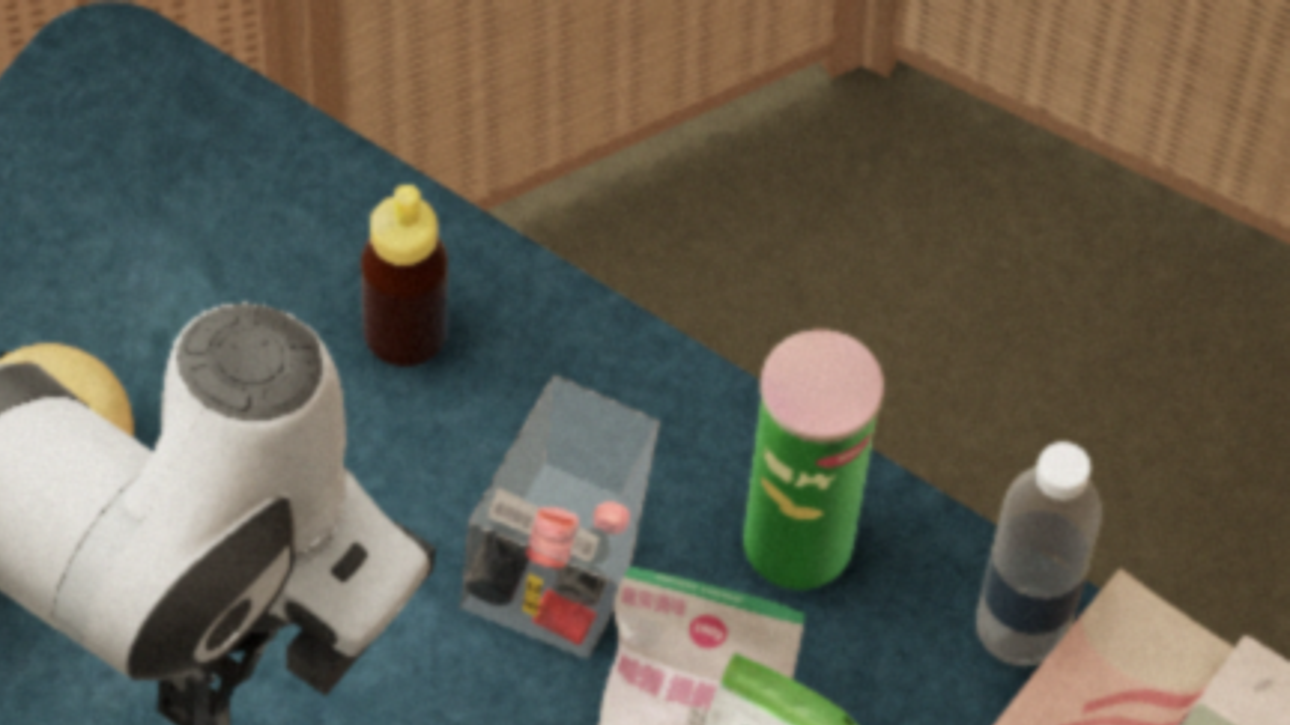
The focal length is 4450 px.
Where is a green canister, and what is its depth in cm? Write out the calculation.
Pixel: (792, 484)
Edges: (749, 492), (859, 507)
Apparent size = √((859 − 749)² + (507 − 492)²) = 111 px
Real size ≈ 6.8 cm
Distance = focal length × real size ÷ apparent size = 4450 × 6.8 ÷ 111 = 272.6 cm
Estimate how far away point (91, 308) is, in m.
2.83
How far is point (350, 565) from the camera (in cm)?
219.6
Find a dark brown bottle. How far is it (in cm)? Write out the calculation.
Pixel: (398, 332)
Edges: (362, 301), (447, 301)
Apparent size = 447 − 362 = 85 px
Real size ≈ 5.3 cm
Distance = focal length × real size ÷ apparent size = 4450 × 5.3 ÷ 85 = 277.5 cm
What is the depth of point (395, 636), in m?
2.73
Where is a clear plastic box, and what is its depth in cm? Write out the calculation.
Pixel: (574, 484)
Edges: (516, 629), (608, 400)
Apparent size = √((608 − 516)² + (629 − 400)²) = 247 px
Real size ≈ 15.2 cm
Distance = focal length × real size ÷ apparent size = 4450 × 15.2 ÷ 247 = 273.8 cm
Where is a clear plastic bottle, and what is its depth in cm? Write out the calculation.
Pixel: (1043, 508)
Edges: (994, 542), (1089, 566)
Apparent size = √((1089 − 994)² + (566 − 542)²) = 98 px
Real size ≈ 5.8 cm
Distance = focal length × real size ÷ apparent size = 4450 × 5.8 ÷ 98 = 263.4 cm
